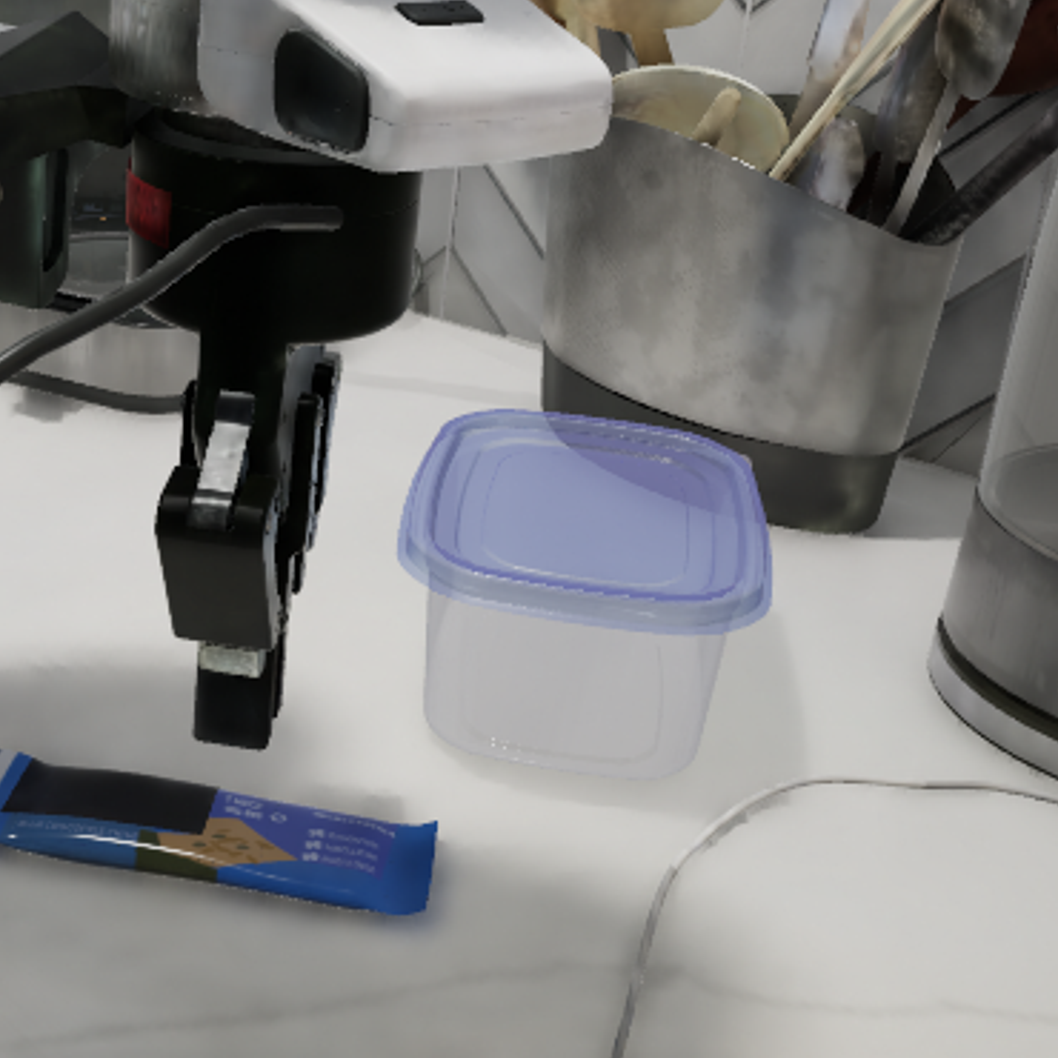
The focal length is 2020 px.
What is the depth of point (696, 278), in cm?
84.4
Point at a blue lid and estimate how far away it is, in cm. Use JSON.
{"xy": [693, 530], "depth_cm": 69.7}
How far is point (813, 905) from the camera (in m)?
0.61
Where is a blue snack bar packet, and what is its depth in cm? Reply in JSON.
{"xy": [158, 822], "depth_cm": 61.1}
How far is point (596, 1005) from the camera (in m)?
0.56
